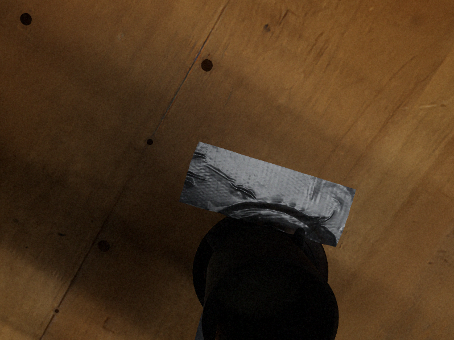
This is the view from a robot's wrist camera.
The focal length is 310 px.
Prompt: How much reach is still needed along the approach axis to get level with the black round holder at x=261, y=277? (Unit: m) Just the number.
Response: 0.077

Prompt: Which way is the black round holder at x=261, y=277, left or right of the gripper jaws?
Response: right

